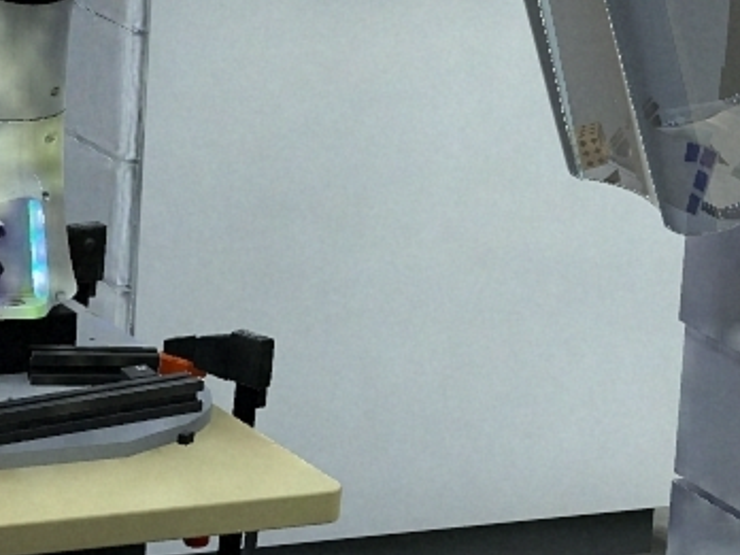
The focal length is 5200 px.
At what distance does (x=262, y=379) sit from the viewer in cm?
383.9

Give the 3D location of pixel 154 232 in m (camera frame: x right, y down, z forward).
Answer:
(-0.234, -0.048, 5.634)

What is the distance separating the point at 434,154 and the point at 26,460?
2.12m

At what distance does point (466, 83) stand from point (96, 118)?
42.1 cm

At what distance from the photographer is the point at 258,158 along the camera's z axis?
5670 mm

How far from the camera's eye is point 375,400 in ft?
19.10

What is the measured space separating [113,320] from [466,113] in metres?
0.47

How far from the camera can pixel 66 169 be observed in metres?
5.73

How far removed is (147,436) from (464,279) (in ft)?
6.90

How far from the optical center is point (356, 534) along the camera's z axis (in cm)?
585.7

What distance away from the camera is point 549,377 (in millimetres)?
5923

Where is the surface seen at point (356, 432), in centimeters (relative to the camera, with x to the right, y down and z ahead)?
(-1.6, 17.4, 582.2)

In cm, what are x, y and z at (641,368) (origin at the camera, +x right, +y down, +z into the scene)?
(31.2, 10.5, 597.9)

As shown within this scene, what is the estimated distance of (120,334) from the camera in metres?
4.00

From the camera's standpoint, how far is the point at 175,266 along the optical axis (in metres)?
5.66

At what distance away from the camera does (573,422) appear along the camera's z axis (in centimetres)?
595.4
